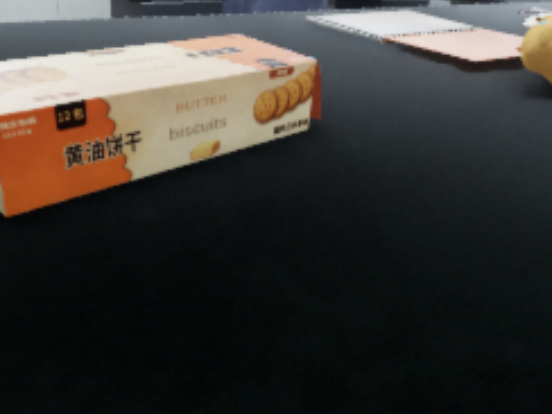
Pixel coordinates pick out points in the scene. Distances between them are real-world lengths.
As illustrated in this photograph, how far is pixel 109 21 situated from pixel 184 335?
0.59 m

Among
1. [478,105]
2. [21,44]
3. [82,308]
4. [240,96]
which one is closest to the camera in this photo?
[82,308]

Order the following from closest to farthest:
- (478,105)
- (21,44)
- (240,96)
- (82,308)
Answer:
1. (82,308)
2. (240,96)
3. (478,105)
4. (21,44)

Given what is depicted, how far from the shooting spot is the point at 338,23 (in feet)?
2.50

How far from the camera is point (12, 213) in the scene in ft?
0.90

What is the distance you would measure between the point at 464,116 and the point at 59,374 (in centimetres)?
39.2

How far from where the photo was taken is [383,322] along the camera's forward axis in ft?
0.75

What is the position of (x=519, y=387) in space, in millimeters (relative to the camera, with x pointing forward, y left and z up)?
(202, -88, -65)

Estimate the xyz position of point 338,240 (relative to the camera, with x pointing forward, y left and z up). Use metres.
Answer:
(0.280, -0.032, -0.017)

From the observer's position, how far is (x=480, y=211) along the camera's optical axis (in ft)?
1.05

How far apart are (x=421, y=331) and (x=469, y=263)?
0.06 metres

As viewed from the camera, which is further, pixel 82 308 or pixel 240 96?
pixel 240 96

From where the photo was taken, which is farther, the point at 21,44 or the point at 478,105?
the point at 21,44

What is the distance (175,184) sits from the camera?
0.32 meters

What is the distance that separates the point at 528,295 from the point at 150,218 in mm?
184

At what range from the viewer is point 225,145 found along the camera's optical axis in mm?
359

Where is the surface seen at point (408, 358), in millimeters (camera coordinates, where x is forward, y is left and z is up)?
(211, -50, -57)

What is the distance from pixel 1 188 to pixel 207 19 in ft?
1.82

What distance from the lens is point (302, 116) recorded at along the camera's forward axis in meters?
0.40

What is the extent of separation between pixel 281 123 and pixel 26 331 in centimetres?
23.1

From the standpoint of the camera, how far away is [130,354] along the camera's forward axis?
0.20 meters

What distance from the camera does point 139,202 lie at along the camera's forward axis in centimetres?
29.8
